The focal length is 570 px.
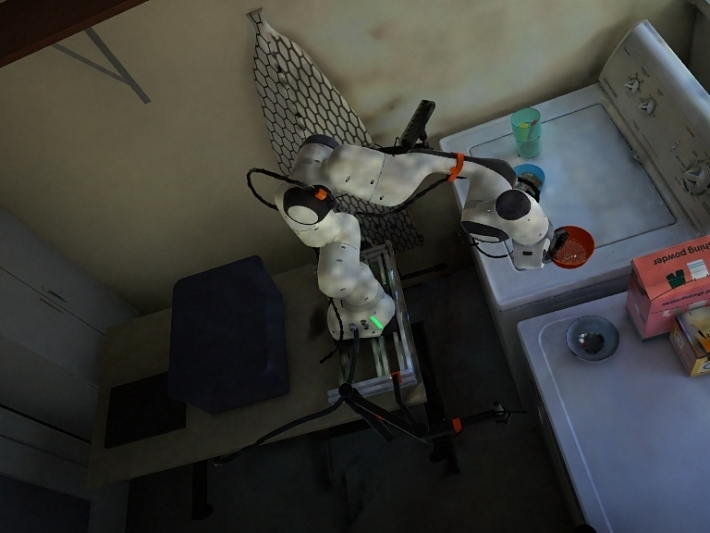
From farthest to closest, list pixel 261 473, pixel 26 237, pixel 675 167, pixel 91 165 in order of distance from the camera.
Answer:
1. pixel 261 473
2. pixel 26 237
3. pixel 91 165
4. pixel 675 167

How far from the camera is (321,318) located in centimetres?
195.8

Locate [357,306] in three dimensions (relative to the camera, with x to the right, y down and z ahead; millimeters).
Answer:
(7, 120, 1713)

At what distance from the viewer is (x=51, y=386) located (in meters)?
2.124

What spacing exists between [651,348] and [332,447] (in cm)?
148.5

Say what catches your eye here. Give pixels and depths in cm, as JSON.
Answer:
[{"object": "green cup", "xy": [528, 139], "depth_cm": 172.0}, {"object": "dark storage tub", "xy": [231, 355], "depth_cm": 172.5}, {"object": "silver bowl", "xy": [598, 336], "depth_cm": 143.5}]

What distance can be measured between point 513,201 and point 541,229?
10.7 cm

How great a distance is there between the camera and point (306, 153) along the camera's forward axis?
1.278 m

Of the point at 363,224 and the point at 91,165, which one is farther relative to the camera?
the point at 363,224

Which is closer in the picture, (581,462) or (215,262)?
(581,462)

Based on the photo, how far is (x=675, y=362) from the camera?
1352 mm

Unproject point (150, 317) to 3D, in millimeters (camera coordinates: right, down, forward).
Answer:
(-788, 197, 2203)

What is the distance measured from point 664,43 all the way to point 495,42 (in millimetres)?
471

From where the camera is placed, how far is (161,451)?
6.152 ft

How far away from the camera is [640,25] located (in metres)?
1.705

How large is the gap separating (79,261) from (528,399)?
183.8 centimetres

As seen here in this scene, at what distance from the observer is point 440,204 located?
2340 millimetres

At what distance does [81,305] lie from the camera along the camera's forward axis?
7.314 feet
